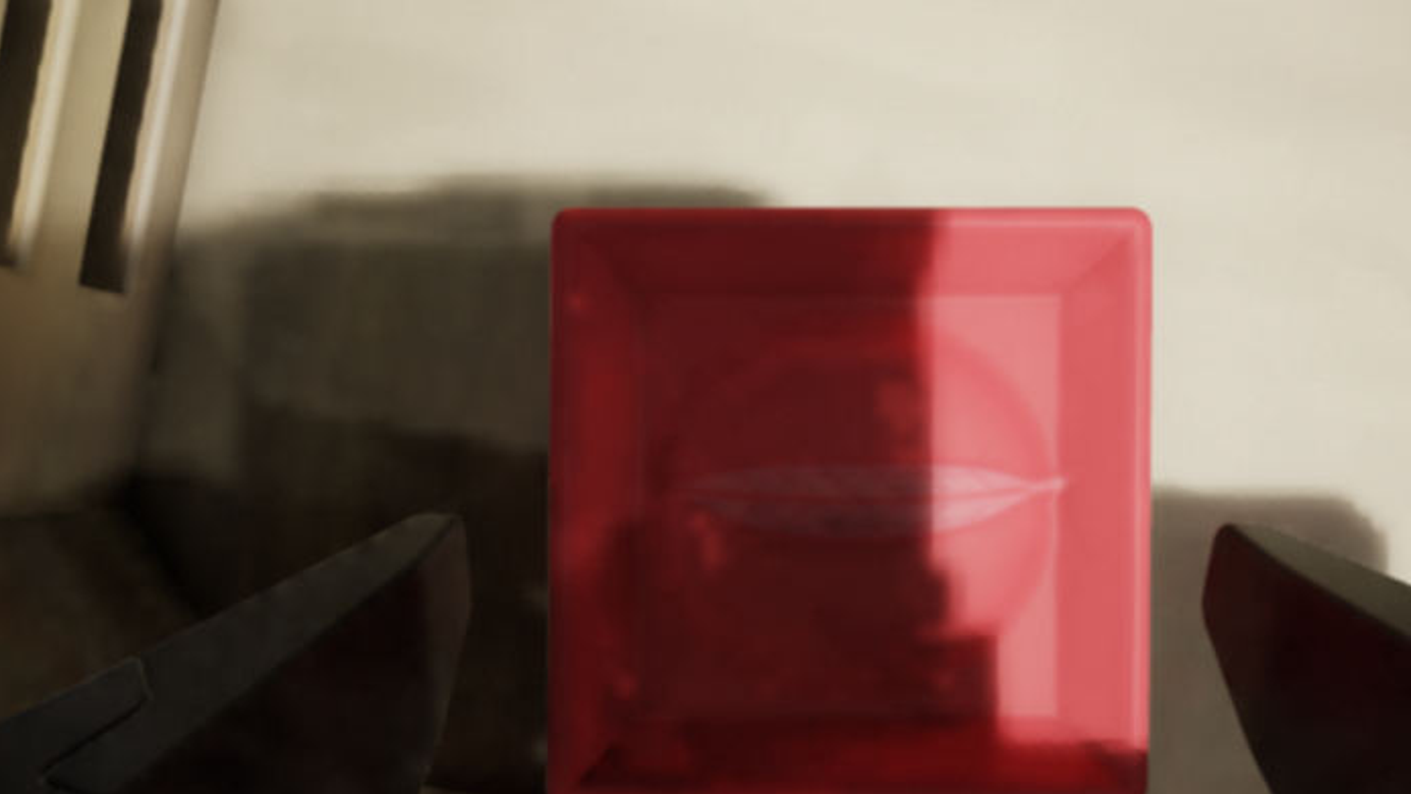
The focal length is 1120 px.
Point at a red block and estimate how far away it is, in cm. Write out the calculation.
Location: (740, 569)
Opposite edges: (547, 509), (1149, 509)
Size in pixels = 1149 - 547 = 602 px
True size ≈ 5.3 cm
Distance from the camera = focal length · true size / size in pixels = 1120 · 5.3 / 602 = 9.9 cm
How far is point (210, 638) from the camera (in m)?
0.077
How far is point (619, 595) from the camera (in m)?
0.102
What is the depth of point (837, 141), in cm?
15.4
